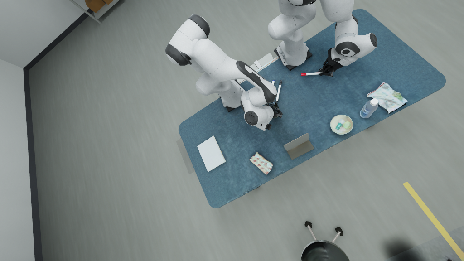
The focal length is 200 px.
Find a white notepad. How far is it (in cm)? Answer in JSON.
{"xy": [210, 149], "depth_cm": 143.7}
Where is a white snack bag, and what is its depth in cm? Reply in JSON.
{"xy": [389, 95], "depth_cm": 110.5}
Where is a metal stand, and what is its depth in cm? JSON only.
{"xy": [295, 150], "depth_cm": 123.7}
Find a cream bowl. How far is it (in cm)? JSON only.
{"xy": [335, 124], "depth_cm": 119.2}
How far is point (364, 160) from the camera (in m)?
1.735
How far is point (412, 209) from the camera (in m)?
1.550
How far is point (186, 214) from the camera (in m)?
2.189
